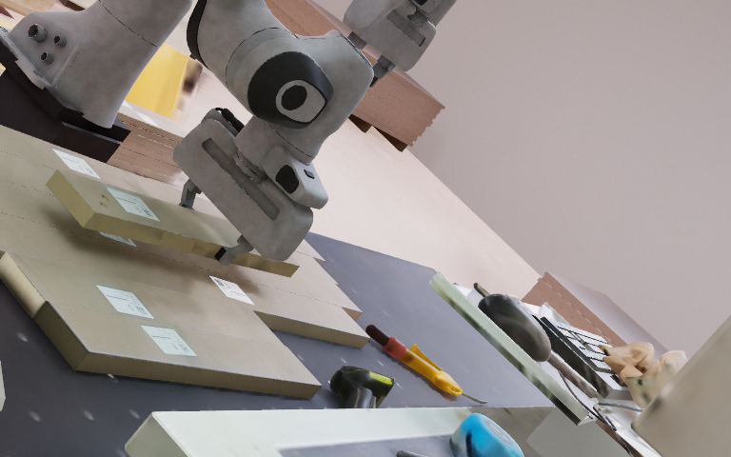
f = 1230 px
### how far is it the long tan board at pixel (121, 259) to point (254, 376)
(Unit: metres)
approximately 0.19 metres

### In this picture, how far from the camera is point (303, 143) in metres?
approximately 1.42 metres

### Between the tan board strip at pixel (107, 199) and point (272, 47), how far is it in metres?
approximately 0.24 metres

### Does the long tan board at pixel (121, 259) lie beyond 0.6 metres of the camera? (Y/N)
Y

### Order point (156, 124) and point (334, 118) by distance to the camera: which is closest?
point (334, 118)

